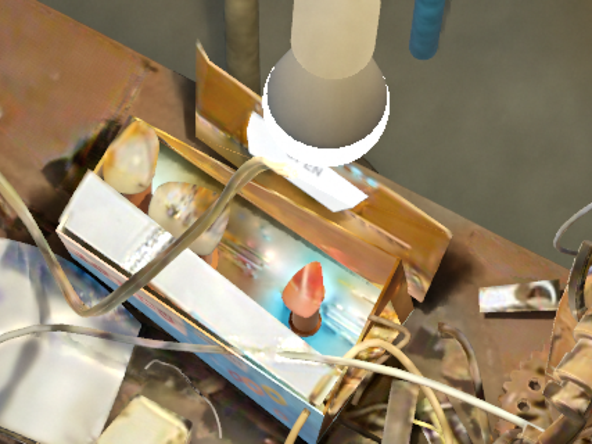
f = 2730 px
[request] What's the range from the camera to the point at (379,361)?
[reply] That's 1.61 m.
[request] what is distance of the small white flat rectangle near (528,293) to the camera
[reply] That's 1.70 m.
[request] Checking: how far is the orange-pink pointed teardrop near (311,283) from my camera right now?
[reply] That's 1.65 m.
